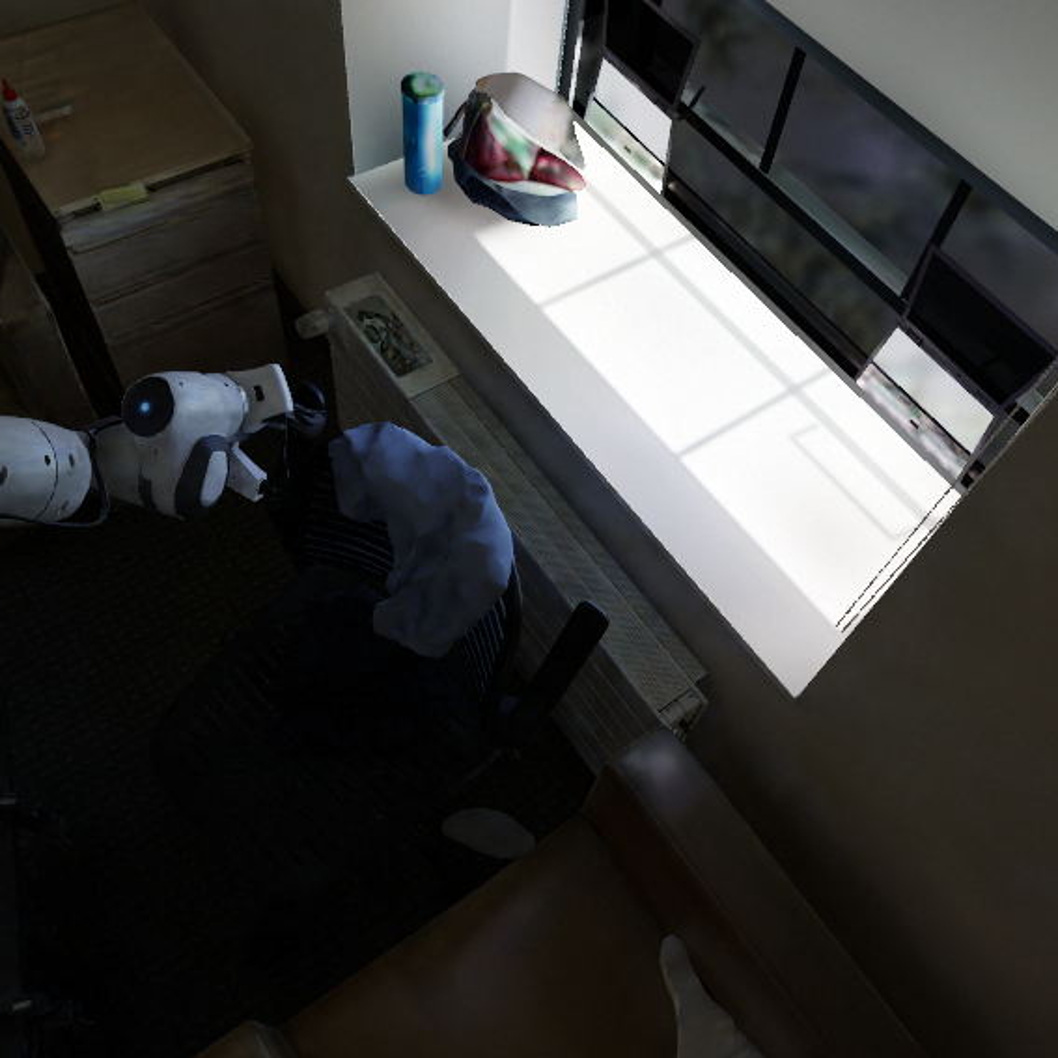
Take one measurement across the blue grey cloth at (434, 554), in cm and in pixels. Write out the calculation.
Actual span ~ 31.3 cm
Edges: (398, 427), (458, 638)
Span in pixels = sqrt((458 - 398)**2 + (638 - 427)**2) = 219 px
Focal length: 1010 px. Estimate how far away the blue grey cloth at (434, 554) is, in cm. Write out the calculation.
Depth = focal length * actual span / span in pixels = 1010 * 31.3 / 219 = 144.4 cm
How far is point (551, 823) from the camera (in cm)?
207.8
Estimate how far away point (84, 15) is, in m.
2.139
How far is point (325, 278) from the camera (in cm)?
235.3
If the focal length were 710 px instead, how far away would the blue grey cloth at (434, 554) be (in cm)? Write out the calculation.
Depth = focal length * actual span / span in pixels = 710 * 31.3 / 219 = 101.5 cm
